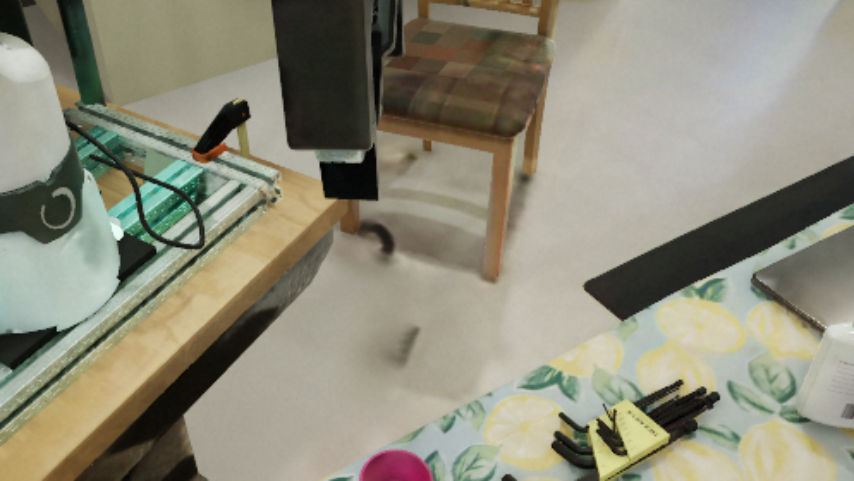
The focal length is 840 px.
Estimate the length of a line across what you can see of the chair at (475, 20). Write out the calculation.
Actual size: about 34.6 cm
Opposite edges: (417, 9), (554, 36)
Size in the image = sqrt((554 - 417)^2 + (36 - 9)^2) = 140 px
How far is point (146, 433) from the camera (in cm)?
75.6
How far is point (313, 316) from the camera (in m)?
1.901
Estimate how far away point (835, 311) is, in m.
0.801
